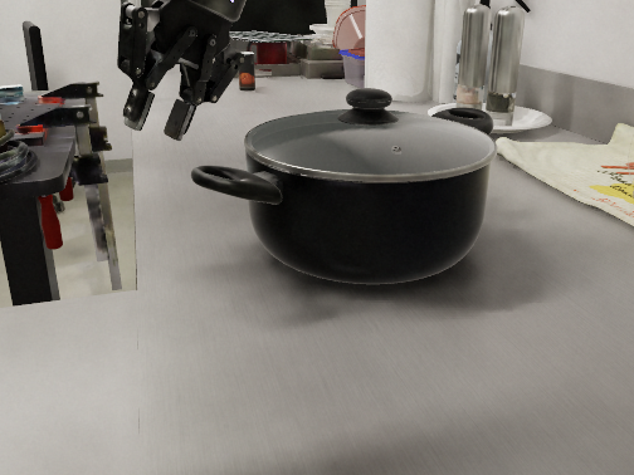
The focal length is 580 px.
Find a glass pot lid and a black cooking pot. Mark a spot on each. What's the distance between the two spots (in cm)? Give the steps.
Glass pot lid: pixel (391, 142), depth ≈ 51.0 cm
Black cooking pot: pixel (386, 226), depth ≈ 48.1 cm
Gap across the image ≈ 7.2 cm
Depth gap = 51.0 − 48.1 = 2.9 cm
Total distance = √(gap across the image² + depth gap²) = √(7.2² + 2.9²) = 7.8 cm
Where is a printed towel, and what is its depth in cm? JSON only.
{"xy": [578, 163], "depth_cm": 85.9}
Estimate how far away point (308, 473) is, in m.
0.323
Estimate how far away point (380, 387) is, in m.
0.392
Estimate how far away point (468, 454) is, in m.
0.337
